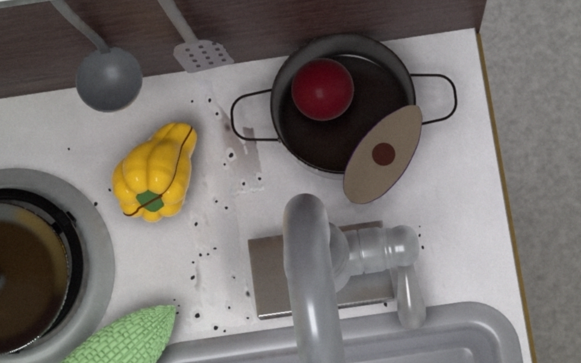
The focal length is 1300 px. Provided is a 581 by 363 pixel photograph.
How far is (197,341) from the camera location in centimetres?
78.7

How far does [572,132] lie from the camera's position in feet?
4.304

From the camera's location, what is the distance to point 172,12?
0.673 metres

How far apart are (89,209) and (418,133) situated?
209 millimetres

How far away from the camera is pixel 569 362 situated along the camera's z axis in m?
1.267

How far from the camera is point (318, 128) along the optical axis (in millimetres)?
808

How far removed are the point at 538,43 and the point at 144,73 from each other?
62.4 centimetres

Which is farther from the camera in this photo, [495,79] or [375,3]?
[495,79]

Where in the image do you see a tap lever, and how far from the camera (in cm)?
[414,314], 75.7 cm

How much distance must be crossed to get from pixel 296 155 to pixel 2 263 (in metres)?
0.189

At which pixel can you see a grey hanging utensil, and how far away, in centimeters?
(106, 76), 76.7 centimeters

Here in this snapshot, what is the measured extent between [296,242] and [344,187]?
0.216 metres

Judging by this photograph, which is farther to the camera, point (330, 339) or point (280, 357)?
point (280, 357)

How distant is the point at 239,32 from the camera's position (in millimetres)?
765

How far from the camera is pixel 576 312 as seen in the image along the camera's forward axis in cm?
127.6

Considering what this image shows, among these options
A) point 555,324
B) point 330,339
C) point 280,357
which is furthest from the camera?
point 555,324

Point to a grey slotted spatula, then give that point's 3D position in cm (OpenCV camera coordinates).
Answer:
(195,42), at (-5.3, -7.8, 73.4)

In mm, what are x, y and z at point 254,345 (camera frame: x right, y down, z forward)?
(-21, 99, 783)

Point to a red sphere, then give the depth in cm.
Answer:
[333, 94], 77.6 cm

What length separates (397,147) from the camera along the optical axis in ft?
2.481

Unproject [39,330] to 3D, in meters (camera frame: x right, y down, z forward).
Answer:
(-0.149, 0.088, 0.772)

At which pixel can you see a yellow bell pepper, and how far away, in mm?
(158, 192), 768 mm
